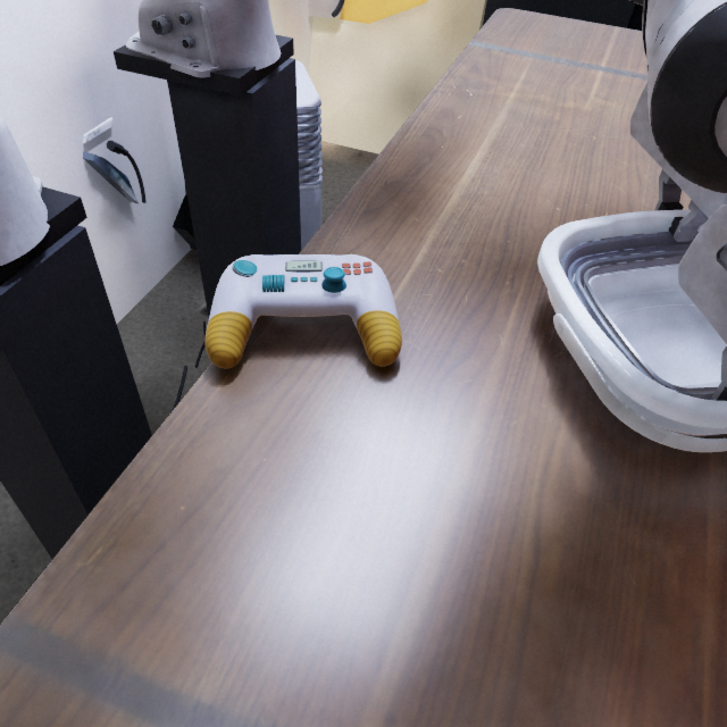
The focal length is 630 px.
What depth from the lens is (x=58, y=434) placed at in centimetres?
70.2

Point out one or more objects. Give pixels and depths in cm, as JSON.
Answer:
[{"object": "game controller", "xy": [265, 290], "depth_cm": 51.3}]

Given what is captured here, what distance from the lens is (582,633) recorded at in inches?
14.99

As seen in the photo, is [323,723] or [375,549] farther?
[375,549]

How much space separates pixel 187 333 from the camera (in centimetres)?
178.3

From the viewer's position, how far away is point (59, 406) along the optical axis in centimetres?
69.0

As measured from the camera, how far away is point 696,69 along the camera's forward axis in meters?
0.261

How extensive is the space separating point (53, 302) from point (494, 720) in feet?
1.785

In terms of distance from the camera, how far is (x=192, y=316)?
1833mm

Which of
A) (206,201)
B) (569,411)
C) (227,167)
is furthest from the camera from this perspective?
(206,201)

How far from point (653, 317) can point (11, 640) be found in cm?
54.3

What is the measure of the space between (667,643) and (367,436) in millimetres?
233

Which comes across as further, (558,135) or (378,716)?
(558,135)

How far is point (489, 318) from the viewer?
0.575 metres

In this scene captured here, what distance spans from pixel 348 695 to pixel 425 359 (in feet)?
0.886

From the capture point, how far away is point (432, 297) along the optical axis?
1.943 feet

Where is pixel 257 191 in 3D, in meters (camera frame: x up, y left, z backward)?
(0.271, 0.168, -0.997)

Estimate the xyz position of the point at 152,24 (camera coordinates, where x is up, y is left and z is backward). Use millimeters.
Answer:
(464, 288, -865)
